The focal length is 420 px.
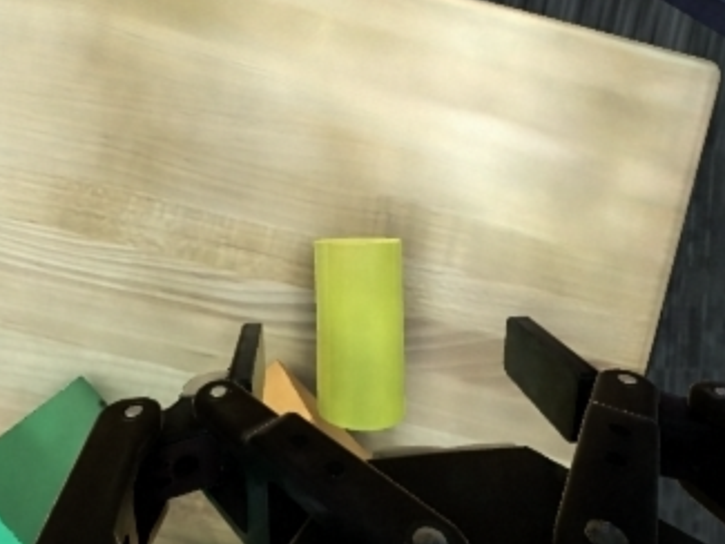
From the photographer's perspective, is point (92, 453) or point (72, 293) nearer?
point (92, 453)

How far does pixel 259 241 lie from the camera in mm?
197

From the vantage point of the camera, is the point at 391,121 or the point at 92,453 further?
the point at 391,121

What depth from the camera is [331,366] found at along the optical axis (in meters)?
0.180

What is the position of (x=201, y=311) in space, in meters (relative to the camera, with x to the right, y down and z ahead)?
(-0.082, 0.016, 0.197)

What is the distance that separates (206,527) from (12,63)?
241 mm

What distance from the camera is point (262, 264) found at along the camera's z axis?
199 millimetres

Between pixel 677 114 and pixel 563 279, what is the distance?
99 mm

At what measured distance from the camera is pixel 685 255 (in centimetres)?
137.4

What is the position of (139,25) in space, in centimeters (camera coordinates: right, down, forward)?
(-10.8, -11.8, 17.1)

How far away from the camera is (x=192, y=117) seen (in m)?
0.182

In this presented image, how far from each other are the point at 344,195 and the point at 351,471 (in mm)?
144

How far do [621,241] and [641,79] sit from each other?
0.081m

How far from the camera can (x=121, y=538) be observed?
0.237 ft

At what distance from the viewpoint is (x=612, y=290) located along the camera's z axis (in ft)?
0.767

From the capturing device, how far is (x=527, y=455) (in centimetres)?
9.6

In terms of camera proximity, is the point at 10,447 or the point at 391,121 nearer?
the point at 10,447
